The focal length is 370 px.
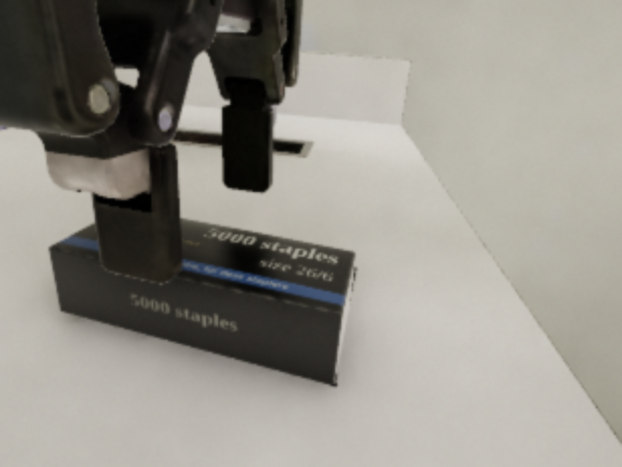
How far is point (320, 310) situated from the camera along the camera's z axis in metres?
0.118

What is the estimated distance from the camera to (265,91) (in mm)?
145

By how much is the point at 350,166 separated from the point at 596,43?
0.482m

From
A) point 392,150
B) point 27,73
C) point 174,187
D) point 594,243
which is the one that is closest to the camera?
point 27,73

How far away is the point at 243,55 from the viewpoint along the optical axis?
13.1 cm

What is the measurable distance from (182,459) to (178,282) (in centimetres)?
4.8

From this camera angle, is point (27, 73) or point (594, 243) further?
point (594, 243)

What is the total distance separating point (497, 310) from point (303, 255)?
96 mm

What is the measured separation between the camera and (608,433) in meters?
0.127

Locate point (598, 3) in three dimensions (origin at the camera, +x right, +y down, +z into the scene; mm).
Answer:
(421, -341, 497)

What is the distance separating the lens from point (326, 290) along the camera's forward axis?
0.126 meters

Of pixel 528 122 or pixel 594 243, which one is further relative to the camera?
pixel 594 243

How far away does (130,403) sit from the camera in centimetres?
12.0

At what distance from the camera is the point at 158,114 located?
7.4cm

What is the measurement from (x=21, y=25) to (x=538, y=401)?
0.548ft

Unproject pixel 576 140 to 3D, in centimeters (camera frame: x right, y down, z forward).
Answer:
(43.3, -15.8, 59.2)

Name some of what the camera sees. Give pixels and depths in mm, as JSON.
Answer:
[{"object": "black box", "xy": [231, 273], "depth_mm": 129}]

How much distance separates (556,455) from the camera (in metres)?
0.119
